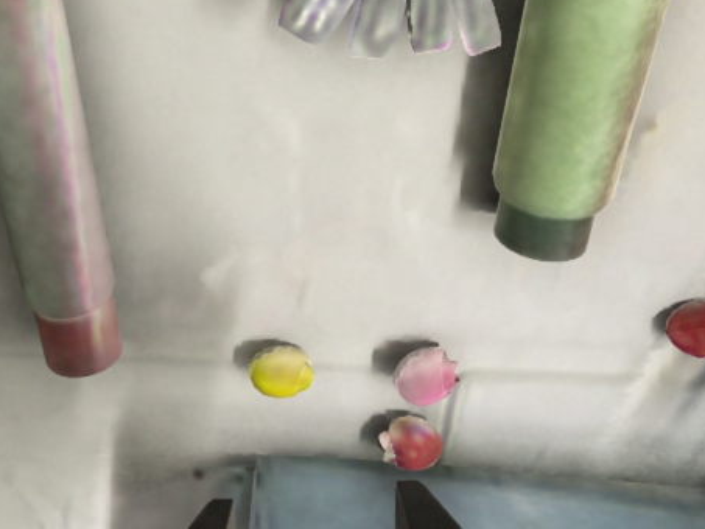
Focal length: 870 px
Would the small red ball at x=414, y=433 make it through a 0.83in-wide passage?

Yes.

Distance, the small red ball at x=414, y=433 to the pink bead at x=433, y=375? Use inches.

0.6in.

